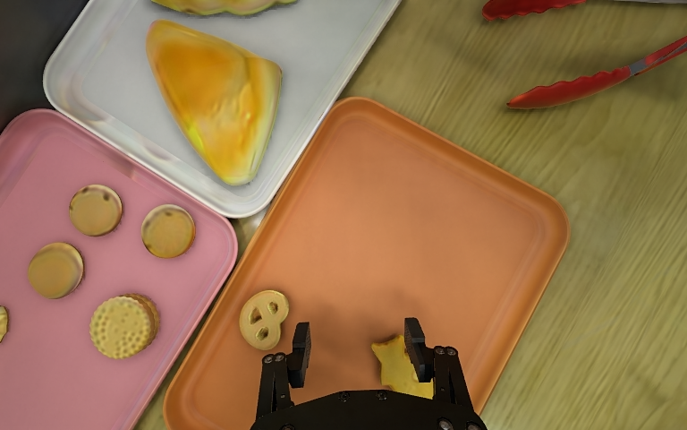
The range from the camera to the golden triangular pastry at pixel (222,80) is 18 centimetres.
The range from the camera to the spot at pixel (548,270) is 20 centimetres.
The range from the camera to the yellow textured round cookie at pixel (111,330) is 20 centimetres.
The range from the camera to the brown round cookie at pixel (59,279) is 21 centimetres.
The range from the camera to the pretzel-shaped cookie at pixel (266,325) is 21 centimetres.
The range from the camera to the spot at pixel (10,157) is 22 centimetres.
